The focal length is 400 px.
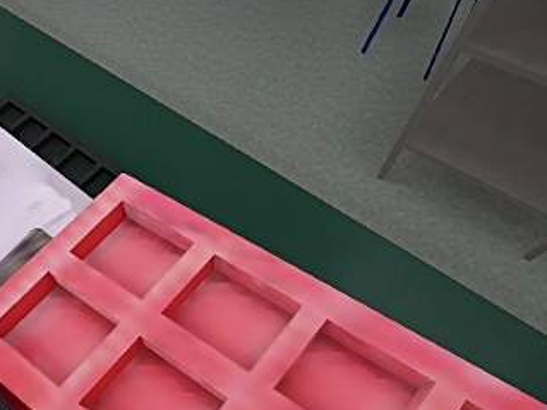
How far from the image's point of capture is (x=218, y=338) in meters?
0.251

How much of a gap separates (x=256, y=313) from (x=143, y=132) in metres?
0.583

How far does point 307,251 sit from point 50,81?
0.629 metres

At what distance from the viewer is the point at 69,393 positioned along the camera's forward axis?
0.195 m

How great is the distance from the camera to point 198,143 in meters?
0.758

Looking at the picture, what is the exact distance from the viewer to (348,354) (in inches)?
10.24

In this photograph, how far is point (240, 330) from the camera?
0.257m

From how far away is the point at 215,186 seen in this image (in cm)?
70.7

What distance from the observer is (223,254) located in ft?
0.870

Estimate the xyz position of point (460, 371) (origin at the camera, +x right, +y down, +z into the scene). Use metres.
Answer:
(0.095, 0.096, 0.244)

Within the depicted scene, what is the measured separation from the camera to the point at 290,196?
0.713 meters

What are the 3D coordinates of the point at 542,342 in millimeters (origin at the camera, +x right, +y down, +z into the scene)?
(331, 195, 622)

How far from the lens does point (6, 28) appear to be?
0.898 metres

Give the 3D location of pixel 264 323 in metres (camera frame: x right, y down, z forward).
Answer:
(-0.010, 0.080, 0.263)
